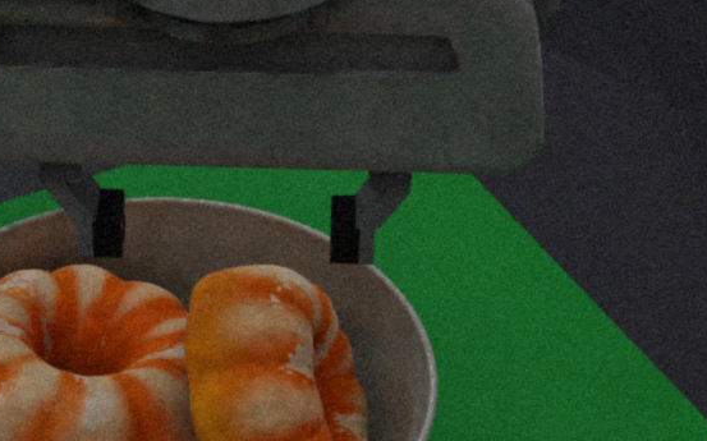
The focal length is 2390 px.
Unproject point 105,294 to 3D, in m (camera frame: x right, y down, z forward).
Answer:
(-0.092, 0.027, 0.886)

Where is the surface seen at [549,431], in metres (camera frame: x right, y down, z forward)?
(0.079, 0.085, 0.960)

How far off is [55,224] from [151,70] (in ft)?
0.62

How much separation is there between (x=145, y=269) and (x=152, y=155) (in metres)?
0.18

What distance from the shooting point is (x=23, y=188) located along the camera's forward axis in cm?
226.2

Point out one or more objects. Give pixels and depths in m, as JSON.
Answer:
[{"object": "orange bread", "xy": [289, 357], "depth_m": 0.814}]

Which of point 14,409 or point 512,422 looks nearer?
point 14,409

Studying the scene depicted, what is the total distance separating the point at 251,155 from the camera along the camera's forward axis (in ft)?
2.48

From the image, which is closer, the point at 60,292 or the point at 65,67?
the point at 65,67

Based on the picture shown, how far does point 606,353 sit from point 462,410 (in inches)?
2.87

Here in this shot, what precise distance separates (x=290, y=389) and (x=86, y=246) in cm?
8.5

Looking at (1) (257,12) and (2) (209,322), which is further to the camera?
(2) (209,322)

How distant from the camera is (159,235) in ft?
3.04

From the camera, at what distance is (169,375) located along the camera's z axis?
851mm

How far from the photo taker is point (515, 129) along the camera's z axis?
0.75 m

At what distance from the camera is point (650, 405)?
3.199ft

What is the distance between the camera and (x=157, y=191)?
3.529ft

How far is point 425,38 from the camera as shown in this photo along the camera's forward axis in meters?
0.73
